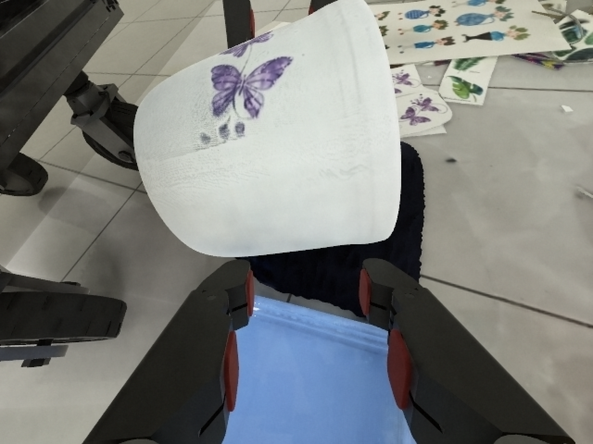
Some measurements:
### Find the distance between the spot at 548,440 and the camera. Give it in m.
About 0.07 metres.

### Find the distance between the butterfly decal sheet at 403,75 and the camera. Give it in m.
About 0.48 metres.

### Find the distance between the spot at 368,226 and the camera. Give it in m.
About 0.19 metres.

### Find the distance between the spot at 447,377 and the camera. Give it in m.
About 0.09 metres.

